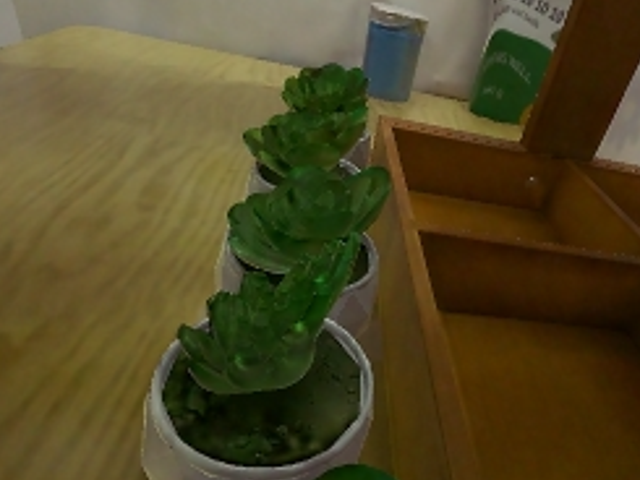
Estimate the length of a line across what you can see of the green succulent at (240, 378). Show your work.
Actual span ~ 5.6 cm
Opposite edges: (152, 387), (370, 366)
Apparent span = sqrt((370 - 152)**2 + (387 - 366)**2) = 219 px
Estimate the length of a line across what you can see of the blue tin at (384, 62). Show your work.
Actual span ~ 5.9 cm
Opposite edges: (363, 58), (414, 68)
Apparent span = sqrt((414 - 363)**2 + (68 - 58)**2) = 52 px
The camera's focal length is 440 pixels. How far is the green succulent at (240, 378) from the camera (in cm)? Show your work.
Distance from the camera = focal length * actual span / apparent span = 440 * 5.6 / 219 = 11.3 cm
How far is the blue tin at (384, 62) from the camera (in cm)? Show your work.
Distance from the camera = focal length * actual span / apparent span = 440 * 5.9 / 52 = 49.9 cm
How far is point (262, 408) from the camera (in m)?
0.111
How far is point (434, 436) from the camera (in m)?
0.112
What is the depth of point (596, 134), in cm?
30.8
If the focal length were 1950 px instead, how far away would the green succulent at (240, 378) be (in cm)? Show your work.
Distance from the camera = focal length * actual span / apparent span = 1950 * 5.6 / 219 = 49.9 cm
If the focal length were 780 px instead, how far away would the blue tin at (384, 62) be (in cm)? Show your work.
Distance from the camera = focal length * actual span / apparent span = 780 * 5.9 / 52 = 88.5 cm
